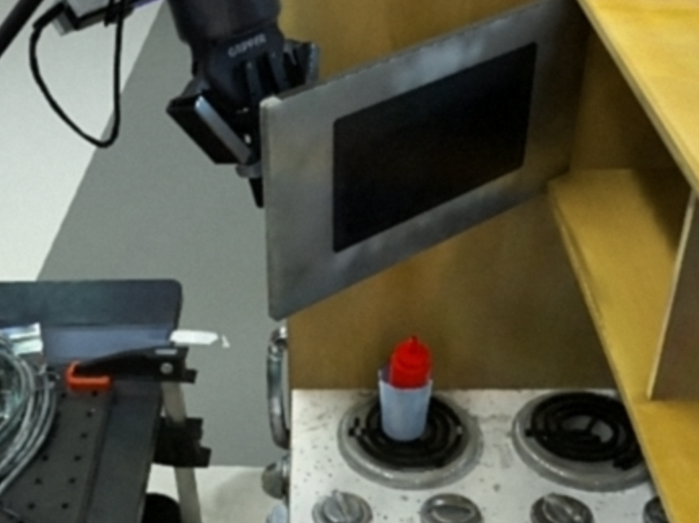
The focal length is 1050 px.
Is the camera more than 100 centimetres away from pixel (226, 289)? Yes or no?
yes
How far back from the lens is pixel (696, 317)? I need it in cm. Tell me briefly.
The depth is 65.4 centimetres.
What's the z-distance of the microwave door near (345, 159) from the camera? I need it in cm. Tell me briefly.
The microwave door near (345, 159) sits about 75.2 centimetres away.
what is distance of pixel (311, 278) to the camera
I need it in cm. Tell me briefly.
About 78.1 centimetres from the camera.
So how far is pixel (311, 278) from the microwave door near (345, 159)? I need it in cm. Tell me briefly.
I get 9.3 centimetres.
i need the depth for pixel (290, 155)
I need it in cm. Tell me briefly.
Maybe 71.5 centimetres.
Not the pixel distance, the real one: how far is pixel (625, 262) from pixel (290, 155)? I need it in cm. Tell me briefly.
Best guess: 28.0 centimetres.
